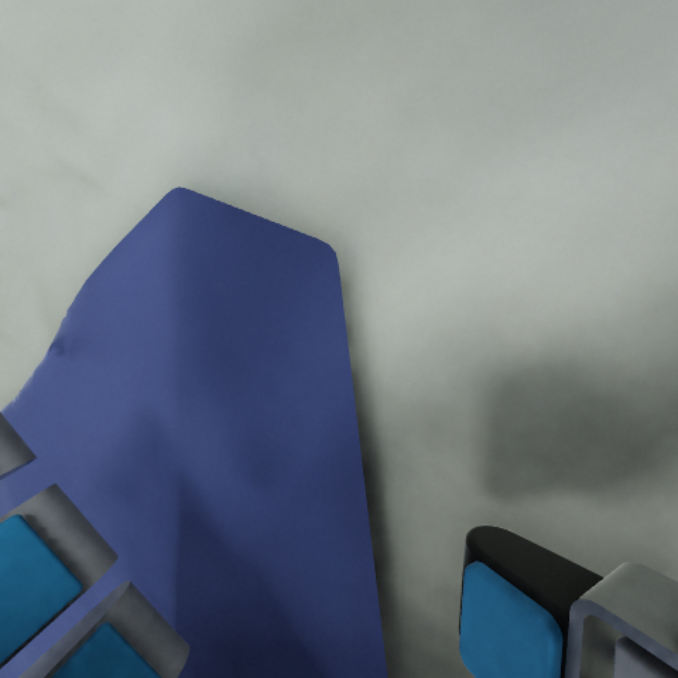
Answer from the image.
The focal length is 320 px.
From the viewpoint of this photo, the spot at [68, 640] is 3.0 in away.
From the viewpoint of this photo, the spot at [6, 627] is 2.5 in away.
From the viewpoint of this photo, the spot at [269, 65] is 4.9 in away.
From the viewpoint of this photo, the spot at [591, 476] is 3.3 in away.
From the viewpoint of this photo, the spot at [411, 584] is 4.1 in away.
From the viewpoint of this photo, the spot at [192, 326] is 5.1 in away.
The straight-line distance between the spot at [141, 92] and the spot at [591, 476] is 9.2 in.
